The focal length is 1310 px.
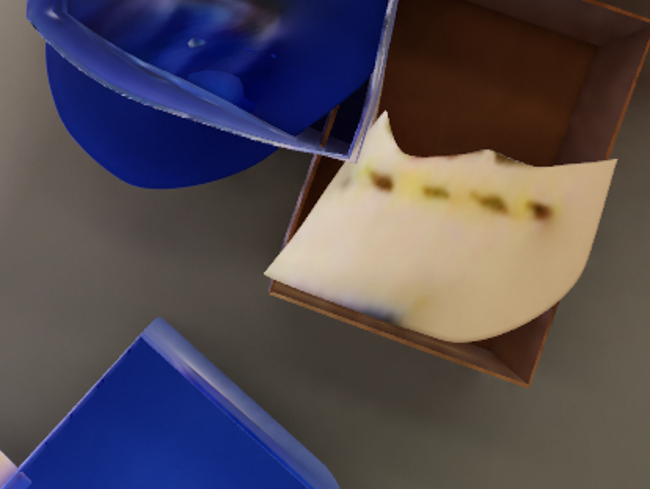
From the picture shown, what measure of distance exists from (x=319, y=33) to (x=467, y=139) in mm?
615

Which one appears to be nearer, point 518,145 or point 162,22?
point 162,22

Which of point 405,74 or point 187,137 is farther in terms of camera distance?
point 405,74

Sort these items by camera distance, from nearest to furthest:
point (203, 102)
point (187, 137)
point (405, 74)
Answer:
point (203, 102)
point (187, 137)
point (405, 74)

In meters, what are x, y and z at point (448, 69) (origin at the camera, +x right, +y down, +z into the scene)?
(0.265, -0.376, 2.811)

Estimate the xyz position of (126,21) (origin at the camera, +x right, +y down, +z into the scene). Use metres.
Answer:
(-0.355, -0.399, 2.309)

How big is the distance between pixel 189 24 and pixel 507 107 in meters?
0.83

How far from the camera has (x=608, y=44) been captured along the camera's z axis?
107.27 inches

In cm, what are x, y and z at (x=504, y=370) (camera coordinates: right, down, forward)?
(34.5, 24.1, 253.7)

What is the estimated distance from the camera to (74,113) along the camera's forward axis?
2.35 meters

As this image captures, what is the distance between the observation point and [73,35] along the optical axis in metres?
2.16

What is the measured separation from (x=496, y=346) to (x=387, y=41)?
2.823 feet

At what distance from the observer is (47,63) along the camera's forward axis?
2.34 metres

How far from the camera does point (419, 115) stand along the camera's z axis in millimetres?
2814

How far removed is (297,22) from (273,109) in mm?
161

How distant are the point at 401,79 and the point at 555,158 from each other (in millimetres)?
372

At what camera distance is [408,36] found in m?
2.80

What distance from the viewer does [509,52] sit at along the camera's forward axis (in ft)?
9.24

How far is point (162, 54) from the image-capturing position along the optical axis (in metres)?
2.33

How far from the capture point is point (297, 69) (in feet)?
7.62

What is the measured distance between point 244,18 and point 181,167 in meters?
0.29

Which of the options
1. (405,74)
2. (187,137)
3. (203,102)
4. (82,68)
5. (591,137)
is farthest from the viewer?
(405,74)

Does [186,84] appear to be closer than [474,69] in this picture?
Yes
